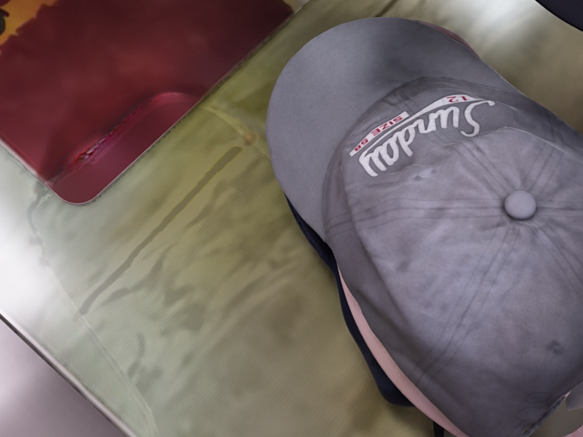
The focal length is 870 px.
I wonder if the grey baseball cap at (516,279) is further away from the camera than pixel (567,406).

nope

Based on this photo, what's the distance between the grey baseball cap at (516,279) and pixel (567,406)?

4.4 inches

Give me the direct distance from pixel (104,121) to pixel (411,171).

10.5 inches

what depth is pixel (512,200) at

16.9 inches

How far is pixel (295,331) from where the picture was taken?

23.3 inches

how far away is pixel (443,182) from the camera in this shot

17.6 inches

From the camera, how far is pixel (411,171)?

18.0 inches

Work out how far pixel (286,353) is from the camera's viewpoint.

23.1 inches

